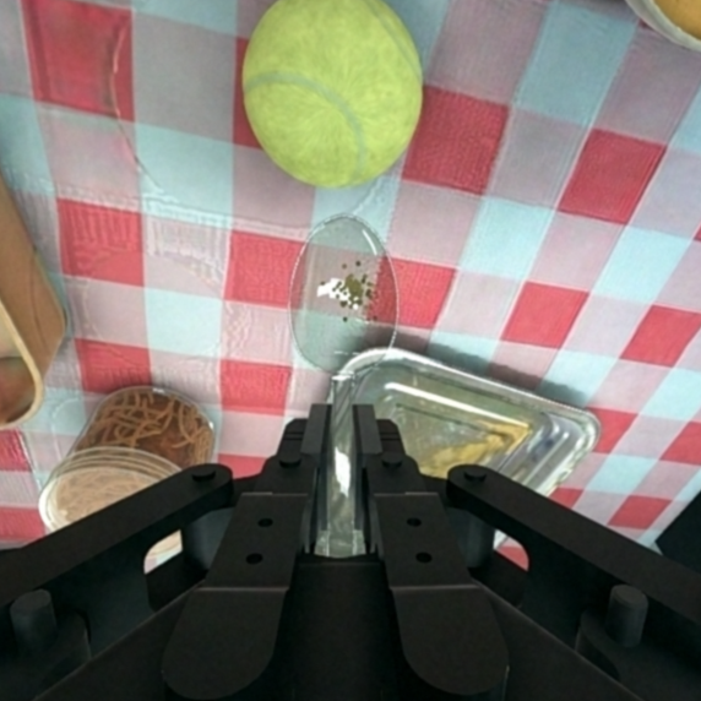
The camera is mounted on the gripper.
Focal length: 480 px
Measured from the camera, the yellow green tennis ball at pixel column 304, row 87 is sixteen centimetres away.
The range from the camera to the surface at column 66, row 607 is eight centimetres.
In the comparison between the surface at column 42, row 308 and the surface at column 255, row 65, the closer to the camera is the surface at column 255, row 65.
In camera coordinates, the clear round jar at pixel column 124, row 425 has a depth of twenty-seven centimetres.
